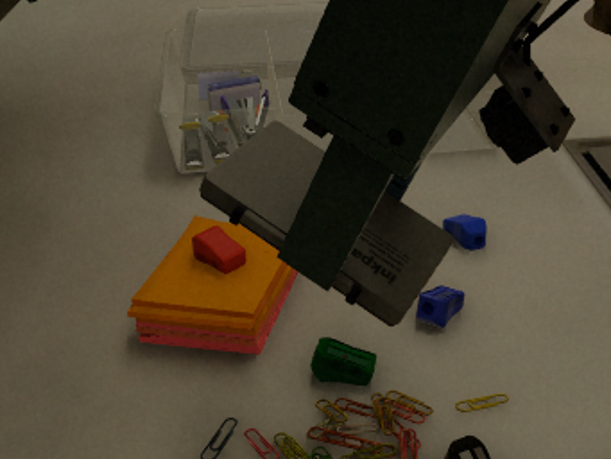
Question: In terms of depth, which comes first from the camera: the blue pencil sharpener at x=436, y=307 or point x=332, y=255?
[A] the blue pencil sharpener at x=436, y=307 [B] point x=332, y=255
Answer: [B] point x=332, y=255

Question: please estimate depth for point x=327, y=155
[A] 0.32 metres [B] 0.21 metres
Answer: [A] 0.32 metres

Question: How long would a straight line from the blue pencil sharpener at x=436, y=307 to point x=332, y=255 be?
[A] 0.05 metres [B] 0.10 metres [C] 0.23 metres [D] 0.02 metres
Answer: [C] 0.23 metres

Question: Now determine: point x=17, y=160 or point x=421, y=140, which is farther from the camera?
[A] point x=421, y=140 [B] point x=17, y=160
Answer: [B] point x=17, y=160

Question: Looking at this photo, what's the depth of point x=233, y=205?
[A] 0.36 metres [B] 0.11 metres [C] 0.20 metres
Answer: [A] 0.36 metres

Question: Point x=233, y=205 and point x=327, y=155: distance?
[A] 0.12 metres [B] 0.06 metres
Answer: [B] 0.06 metres

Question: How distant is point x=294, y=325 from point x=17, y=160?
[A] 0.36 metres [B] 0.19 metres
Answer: [A] 0.36 metres

